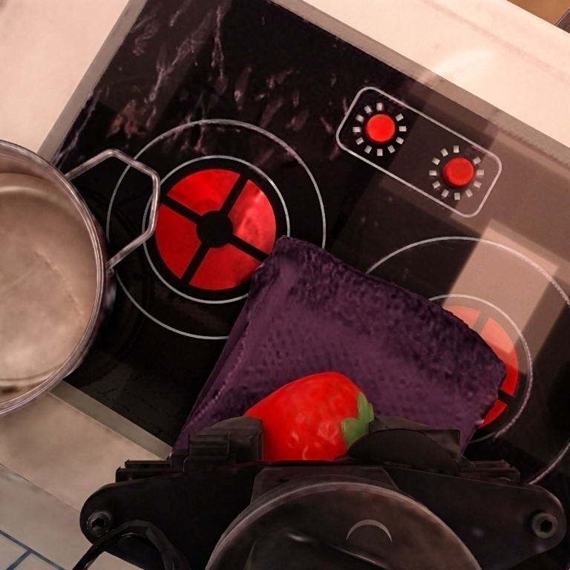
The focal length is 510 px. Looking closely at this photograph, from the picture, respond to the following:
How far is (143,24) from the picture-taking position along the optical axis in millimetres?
215

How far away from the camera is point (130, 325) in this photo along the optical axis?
0.208m

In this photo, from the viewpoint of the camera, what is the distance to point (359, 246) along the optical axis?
0.209 meters

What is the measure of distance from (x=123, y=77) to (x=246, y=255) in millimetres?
92

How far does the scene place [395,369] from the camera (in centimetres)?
19.5

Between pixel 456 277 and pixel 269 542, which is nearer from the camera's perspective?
pixel 269 542

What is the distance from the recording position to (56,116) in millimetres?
218

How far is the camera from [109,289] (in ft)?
0.639

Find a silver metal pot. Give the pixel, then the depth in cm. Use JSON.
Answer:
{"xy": [41, 217], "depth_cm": 20.9}

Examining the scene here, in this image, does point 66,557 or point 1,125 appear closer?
point 66,557

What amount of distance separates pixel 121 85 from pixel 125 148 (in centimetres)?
2.7

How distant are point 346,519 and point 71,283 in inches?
6.87

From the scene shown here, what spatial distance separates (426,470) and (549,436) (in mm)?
124

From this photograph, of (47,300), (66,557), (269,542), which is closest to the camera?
(269,542)

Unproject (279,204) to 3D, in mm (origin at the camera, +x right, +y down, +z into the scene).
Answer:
(-2, -33, 210)

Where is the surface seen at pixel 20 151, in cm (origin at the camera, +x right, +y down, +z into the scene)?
(-9.4, -4.7, 17.9)

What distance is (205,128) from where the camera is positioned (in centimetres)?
21.2

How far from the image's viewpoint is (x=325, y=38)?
0.701 ft
